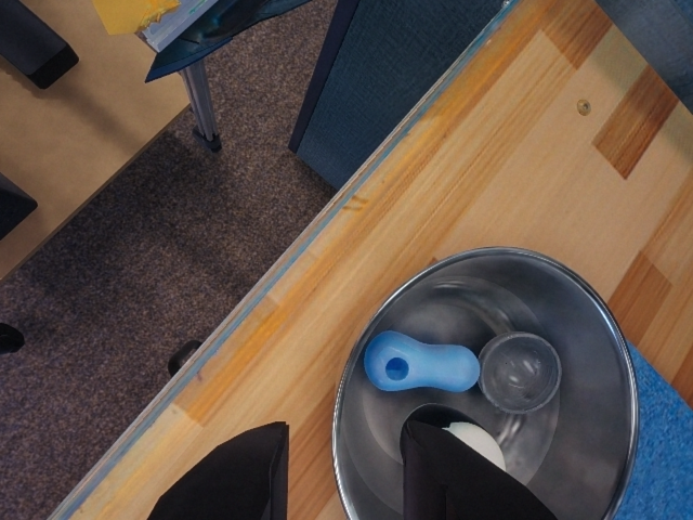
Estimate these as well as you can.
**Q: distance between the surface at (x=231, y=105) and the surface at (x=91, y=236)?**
~316 mm

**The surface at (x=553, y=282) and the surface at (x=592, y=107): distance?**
~117 mm

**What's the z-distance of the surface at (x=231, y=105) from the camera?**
~673 mm

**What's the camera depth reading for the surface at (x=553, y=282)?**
~147 mm

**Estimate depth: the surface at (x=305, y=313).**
~160 mm

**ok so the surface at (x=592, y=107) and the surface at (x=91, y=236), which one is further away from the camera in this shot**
The surface at (x=91, y=236)

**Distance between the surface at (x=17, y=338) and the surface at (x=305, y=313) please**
~610 mm

